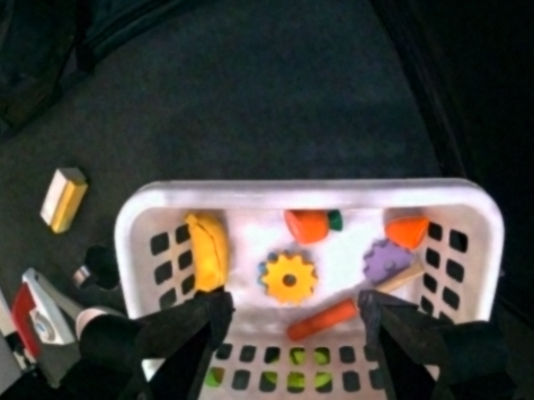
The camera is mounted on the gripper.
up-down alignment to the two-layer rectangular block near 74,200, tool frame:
up 0.025 metres
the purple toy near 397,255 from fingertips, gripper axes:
right 0.095 metres; down 0.026 metres; forward 0.131 metres
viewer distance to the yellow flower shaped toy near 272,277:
0.261 metres
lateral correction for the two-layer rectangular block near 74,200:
left
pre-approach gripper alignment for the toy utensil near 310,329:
right 0.011 metres; down 0.100 metres
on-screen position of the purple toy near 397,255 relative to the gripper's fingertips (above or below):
above
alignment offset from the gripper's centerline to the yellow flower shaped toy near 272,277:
left 0.025 metres; down 0.043 metres
